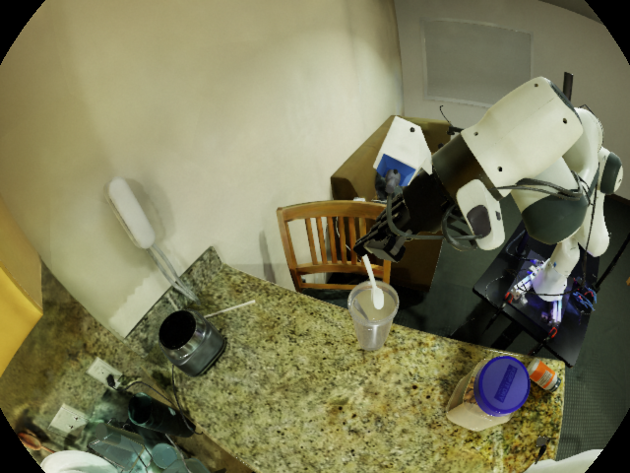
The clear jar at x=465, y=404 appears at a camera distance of 31.2 cm.
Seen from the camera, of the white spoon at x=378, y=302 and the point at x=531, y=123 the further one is the white spoon at x=378, y=302.
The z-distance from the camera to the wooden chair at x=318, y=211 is 99.5 cm.
